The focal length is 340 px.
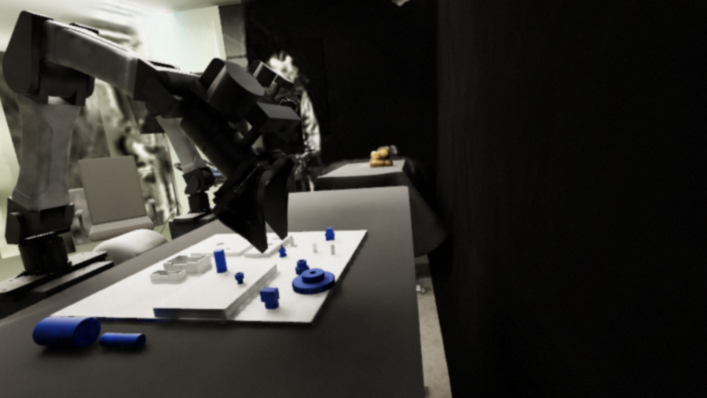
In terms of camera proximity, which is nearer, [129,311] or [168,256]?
[129,311]

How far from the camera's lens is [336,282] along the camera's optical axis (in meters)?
0.51

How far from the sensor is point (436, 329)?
1973 mm

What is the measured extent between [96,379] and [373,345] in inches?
11.01

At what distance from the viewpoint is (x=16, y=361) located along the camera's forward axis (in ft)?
1.28

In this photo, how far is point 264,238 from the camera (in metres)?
0.46

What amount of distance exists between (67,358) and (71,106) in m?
0.42

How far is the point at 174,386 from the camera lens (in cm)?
32.2

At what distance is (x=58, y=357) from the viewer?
0.39 metres

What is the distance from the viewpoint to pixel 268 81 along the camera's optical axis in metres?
1.04

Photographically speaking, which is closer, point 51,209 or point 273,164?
point 273,164

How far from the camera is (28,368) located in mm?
376

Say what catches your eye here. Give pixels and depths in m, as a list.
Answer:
- thin blue rod [121,337]: 0.392 m
- large blue cylinder [58,329]: 0.398 m

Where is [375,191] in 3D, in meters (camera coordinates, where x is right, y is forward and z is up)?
(0.087, 1.326, 0.028)

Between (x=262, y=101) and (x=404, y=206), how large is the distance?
1.752 ft

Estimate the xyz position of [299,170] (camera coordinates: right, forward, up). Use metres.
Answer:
(-0.374, 2.384, 0.199)

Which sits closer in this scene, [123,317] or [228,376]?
[228,376]

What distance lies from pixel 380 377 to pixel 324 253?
34.6 centimetres
